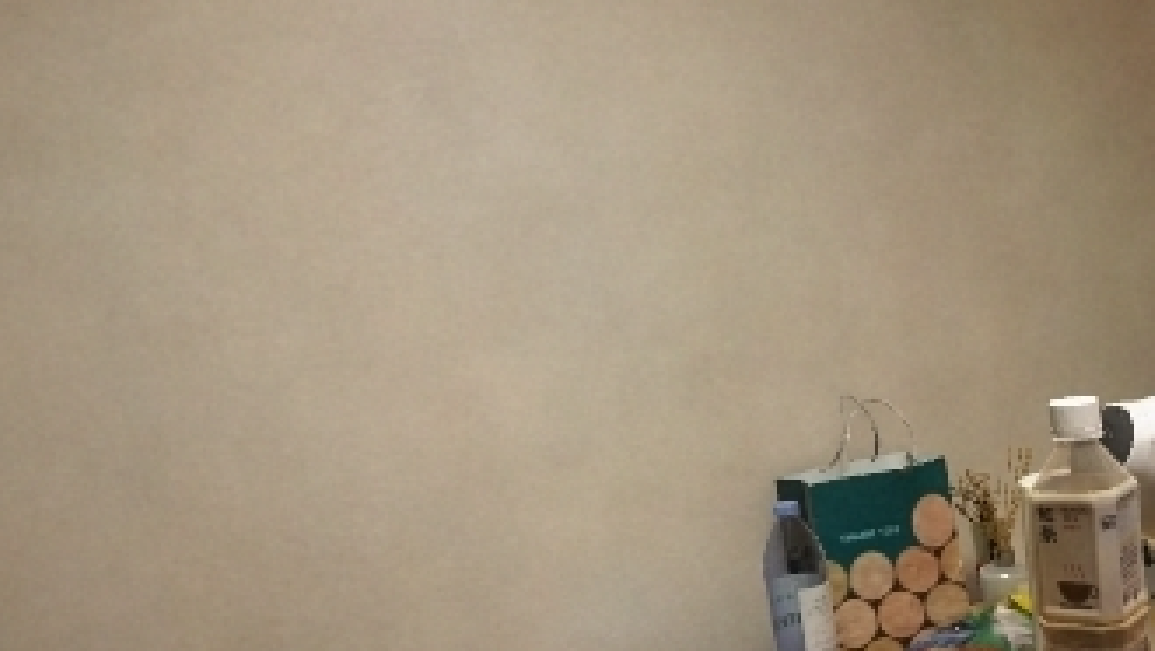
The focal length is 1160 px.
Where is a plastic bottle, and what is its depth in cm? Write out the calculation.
Position in the image: (1090, 631)
Endpoints: (1036, 591), (1144, 581)
Size in the image = √((1144 − 1036)² + (591 − 581)²) = 108 px
Actual size ≈ 6.7 cm
Distance = focal length × actual size / size in the image = 1160 × 6.7 / 108 = 72.0 cm
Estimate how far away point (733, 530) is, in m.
1.601
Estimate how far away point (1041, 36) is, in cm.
180.5
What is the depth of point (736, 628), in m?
1.615
